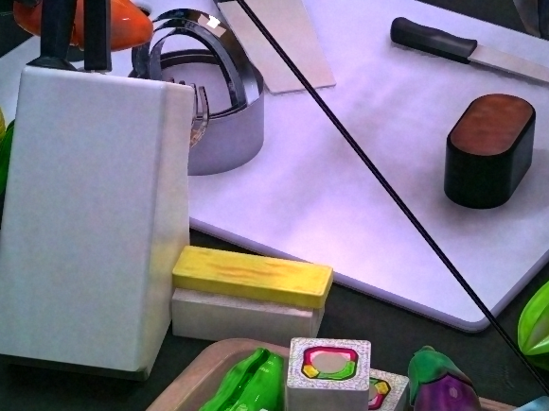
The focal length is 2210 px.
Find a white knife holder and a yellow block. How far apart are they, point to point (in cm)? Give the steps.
White knife holder: at (121, 207), depth ~ 102.5 cm
Yellow block: at (260, 280), depth ~ 107.0 cm
Offset across the image ~ 7.3 cm
Depth offset = 107.0 - 102.5 = 4.5 cm
Straight-line distance = sqrt(offset across the image**2 + depth offset**2) = sqrt(7.3**2 + 4.5**2) = 8.6 cm
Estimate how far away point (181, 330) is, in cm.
108.4
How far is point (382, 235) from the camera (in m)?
1.151
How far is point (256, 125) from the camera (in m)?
1.203
